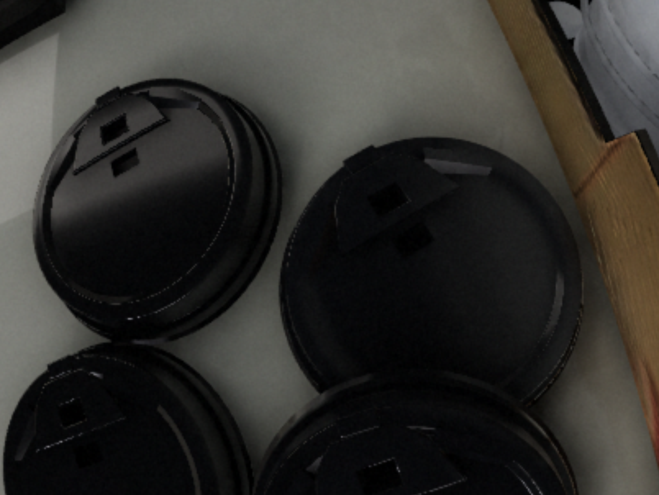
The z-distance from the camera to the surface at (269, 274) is 161mm.
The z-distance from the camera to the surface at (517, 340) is 130mm.
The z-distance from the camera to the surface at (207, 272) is 147mm.
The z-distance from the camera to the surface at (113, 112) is 167mm.
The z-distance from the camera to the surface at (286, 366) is 153mm.
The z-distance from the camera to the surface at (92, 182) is 164mm.
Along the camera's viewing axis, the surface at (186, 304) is 150mm out.
